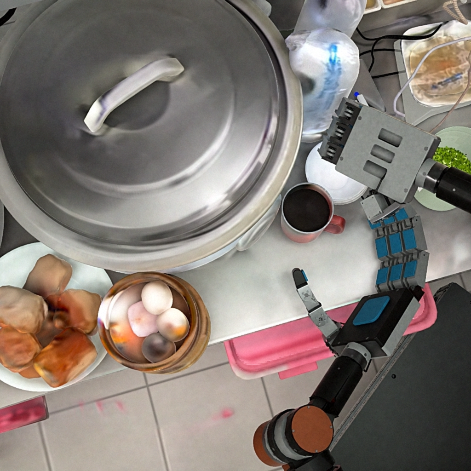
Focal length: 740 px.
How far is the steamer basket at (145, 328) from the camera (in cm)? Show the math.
Real size ≈ 14.8 cm
Opposite edges: (97, 321), (200, 321)
Size in the image = 200 − 97 = 103 px
Distance = focal length × real size ÷ size in the image = 740 × 14.8 ÷ 103 = 106.3 cm
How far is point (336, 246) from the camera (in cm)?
127.3
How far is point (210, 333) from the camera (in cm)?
124.1
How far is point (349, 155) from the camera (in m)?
1.053
